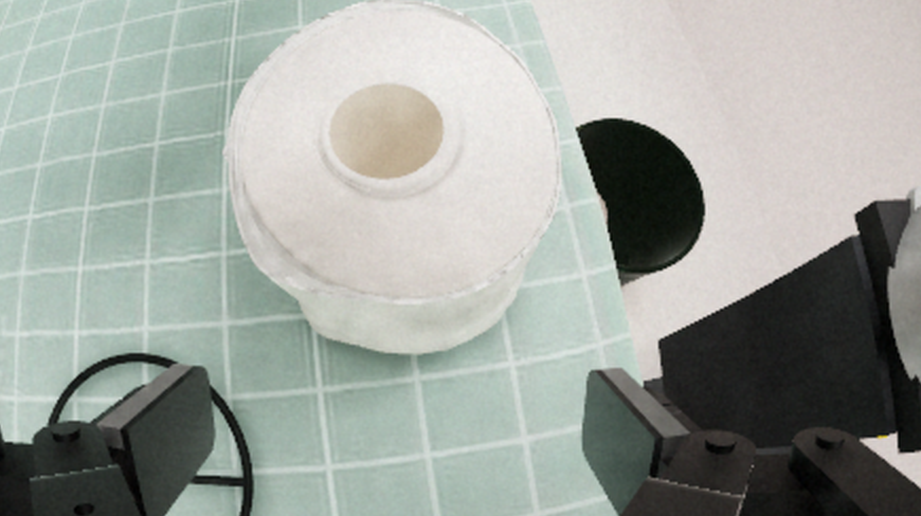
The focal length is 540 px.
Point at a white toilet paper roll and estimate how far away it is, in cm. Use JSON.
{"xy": [382, 199], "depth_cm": 17.7}
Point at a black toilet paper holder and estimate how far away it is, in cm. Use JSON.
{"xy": [225, 409], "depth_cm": 23.7}
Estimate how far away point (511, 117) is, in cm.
19.1
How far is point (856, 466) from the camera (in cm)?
5.1
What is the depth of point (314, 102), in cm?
19.3
